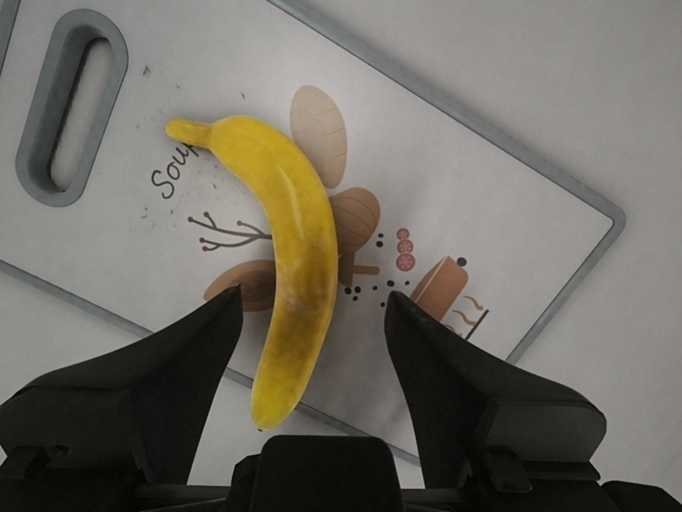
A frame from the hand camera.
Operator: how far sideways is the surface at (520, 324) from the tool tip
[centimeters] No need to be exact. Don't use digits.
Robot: fourteen centimetres to the right
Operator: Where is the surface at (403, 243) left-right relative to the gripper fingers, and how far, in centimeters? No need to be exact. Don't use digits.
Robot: five centimetres to the right
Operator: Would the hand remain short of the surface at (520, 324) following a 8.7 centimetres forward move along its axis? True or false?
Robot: false
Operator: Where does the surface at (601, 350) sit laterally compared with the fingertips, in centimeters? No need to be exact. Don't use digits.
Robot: twenty-one centimetres to the right
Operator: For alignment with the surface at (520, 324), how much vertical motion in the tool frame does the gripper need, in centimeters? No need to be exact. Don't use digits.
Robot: four centimetres down
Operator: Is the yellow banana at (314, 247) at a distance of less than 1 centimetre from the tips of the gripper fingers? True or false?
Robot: false
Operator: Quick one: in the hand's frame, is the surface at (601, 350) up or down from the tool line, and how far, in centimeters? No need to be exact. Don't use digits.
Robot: seven centimetres down
